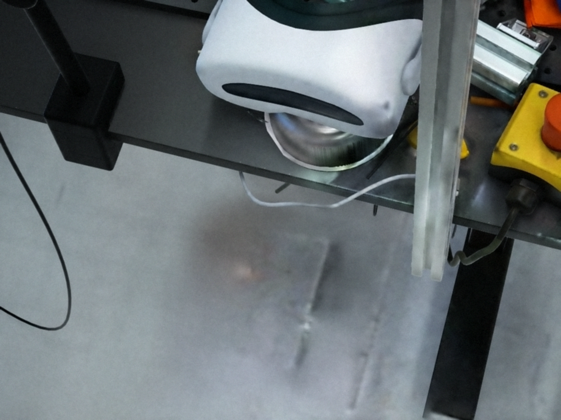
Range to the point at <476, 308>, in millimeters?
That's 1611 millimetres.
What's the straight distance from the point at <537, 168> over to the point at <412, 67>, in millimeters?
roughly 139 millimetres
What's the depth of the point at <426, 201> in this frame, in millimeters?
It's roughly 873 millimetres from the lens.
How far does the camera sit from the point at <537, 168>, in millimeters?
Around 913 millimetres.
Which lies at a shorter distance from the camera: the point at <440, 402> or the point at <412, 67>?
It's the point at <412, 67>.
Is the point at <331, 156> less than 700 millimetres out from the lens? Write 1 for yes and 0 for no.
0
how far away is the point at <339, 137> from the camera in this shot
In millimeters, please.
Somewhere near 940 millimetres.
